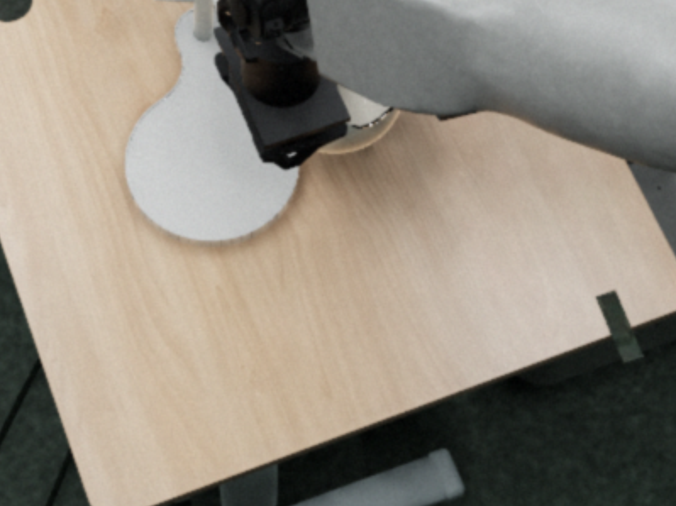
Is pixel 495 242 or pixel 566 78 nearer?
pixel 566 78

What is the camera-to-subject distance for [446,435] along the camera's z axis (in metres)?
2.08

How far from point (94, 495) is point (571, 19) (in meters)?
0.73

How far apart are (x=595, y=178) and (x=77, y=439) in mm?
558

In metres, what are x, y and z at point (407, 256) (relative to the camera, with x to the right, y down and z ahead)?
(0.066, 0.003, 1.486)

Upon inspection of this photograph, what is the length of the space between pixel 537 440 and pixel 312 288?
0.71 m

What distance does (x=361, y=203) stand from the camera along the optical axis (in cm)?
150.5

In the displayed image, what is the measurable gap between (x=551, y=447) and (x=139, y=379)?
81.3 centimetres

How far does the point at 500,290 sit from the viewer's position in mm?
1477

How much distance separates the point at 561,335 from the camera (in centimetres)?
146.2

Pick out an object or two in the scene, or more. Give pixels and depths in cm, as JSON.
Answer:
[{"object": "white stand", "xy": [226, 197], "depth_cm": 148.6}]

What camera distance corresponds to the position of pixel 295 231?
1.49m

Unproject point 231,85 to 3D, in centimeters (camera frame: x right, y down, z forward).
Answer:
(-7.7, -12.2, 112.6)

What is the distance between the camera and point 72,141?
1517mm

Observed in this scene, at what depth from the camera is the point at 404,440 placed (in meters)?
2.07

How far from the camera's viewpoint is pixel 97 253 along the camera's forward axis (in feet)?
4.83
